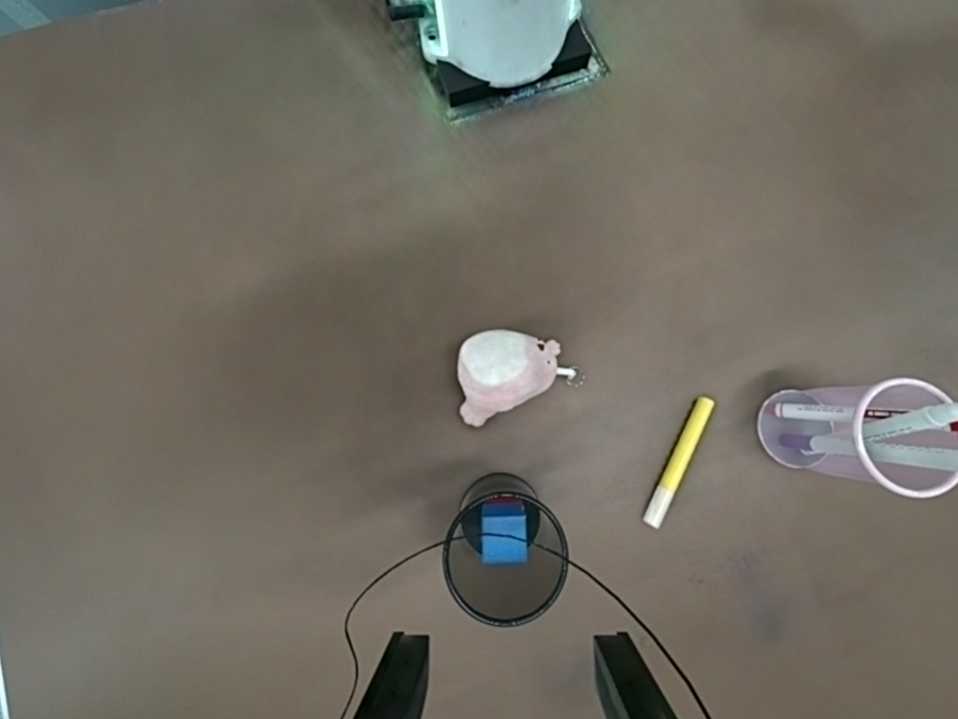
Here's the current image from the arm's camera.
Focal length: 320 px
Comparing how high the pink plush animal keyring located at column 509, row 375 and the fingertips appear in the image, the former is higher.
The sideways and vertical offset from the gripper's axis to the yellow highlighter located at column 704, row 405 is 20 centimetres to the right and 11 centimetres up.
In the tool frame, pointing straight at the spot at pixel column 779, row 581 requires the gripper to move down.
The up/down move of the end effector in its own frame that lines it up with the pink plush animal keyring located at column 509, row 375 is 13 centimetres up.
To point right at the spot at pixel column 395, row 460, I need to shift 11 centimetres to the left and 5 centimetres up.
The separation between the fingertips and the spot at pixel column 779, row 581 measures 34 centimetres.
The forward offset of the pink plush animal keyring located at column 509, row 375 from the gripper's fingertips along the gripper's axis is 11 centimetres.
